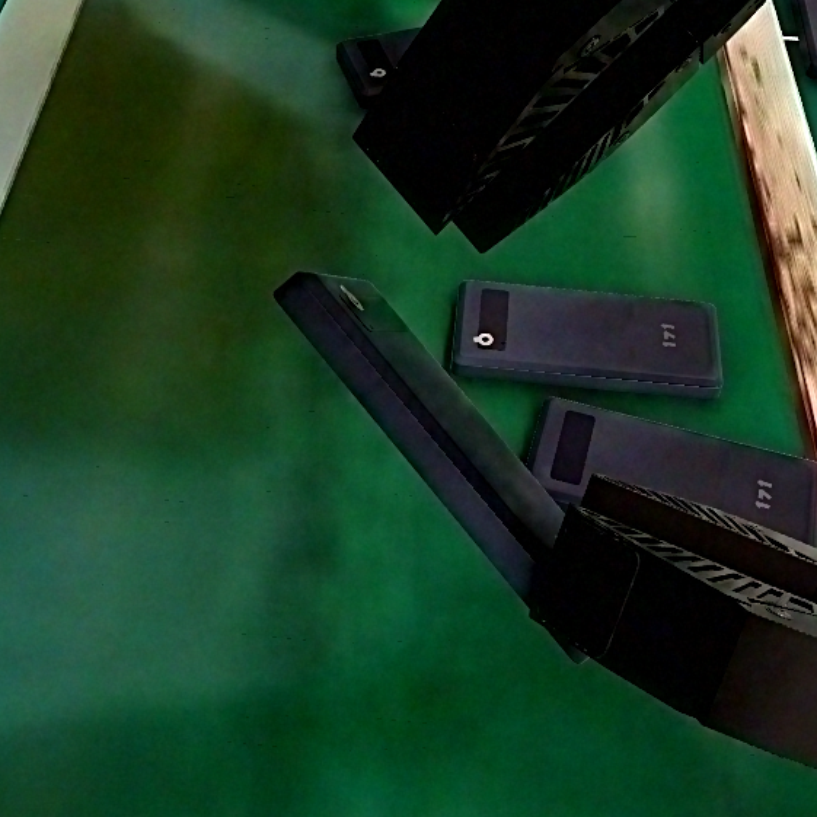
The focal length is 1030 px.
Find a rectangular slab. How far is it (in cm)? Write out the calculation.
Pixel: (549, 332)
Endpoints: (454, 327), (720, 352)
Apparent size = sqrt((720 - 454)^2 + (352 - 327)^2) = 267 px
Actual size ≈ 11.2 cm
Distance from the camera = focal length * actual size / apparent size = 1030 * 11.2 / 267 = 43.2 cm
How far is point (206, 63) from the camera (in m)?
0.542
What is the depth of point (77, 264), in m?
0.453
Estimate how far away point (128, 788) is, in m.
0.325
